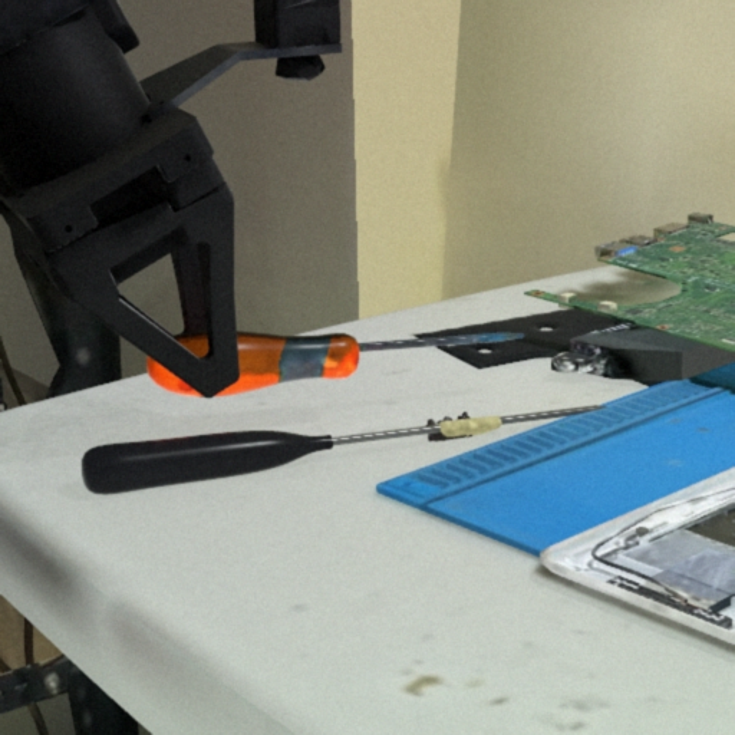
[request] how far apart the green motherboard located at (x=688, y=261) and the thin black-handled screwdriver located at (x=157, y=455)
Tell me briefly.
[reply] Somewhere around 29.7 centimeters.
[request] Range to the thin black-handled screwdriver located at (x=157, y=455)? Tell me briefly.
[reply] Roughly 58.5 centimeters from the viewpoint.
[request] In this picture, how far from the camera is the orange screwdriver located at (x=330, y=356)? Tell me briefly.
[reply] 63.3 centimeters or so.
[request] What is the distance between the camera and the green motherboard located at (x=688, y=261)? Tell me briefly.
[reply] Somewhere near 77.0 centimeters.
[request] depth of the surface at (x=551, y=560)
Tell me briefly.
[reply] Approximately 51.6 centimeters.
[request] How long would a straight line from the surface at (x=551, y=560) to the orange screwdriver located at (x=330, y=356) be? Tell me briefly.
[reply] Around 15.0 centimeters.
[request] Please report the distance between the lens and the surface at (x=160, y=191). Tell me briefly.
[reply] Looks like 58.4 centimeters.
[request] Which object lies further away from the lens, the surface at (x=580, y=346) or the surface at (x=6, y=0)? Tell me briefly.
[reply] The surface at (x=580, y=346), it's more distant.
